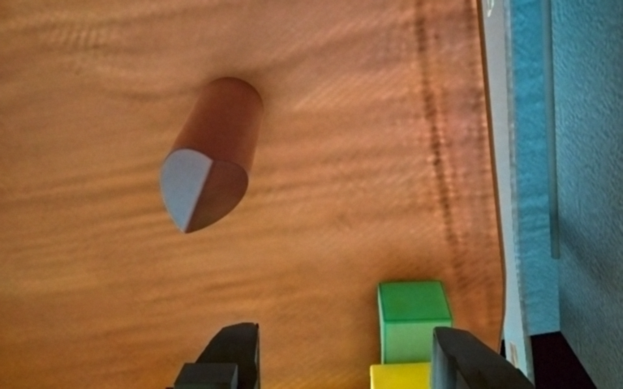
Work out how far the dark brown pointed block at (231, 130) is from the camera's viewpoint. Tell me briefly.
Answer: Estimated at 20.3 centimetres.
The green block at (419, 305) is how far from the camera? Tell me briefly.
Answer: 27.5 centimetres.
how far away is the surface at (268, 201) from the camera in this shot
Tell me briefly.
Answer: Approximately 27.5 centimetres.
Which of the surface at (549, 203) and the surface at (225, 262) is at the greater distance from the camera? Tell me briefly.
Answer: It's the surface at (549, 203).
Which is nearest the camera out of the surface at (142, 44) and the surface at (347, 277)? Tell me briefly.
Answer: The surface at (142, 44).
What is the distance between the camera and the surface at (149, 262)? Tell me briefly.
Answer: Its depth is about 29.0 centimetres.
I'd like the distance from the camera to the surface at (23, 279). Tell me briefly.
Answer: It's about 29.5 centimetres away.
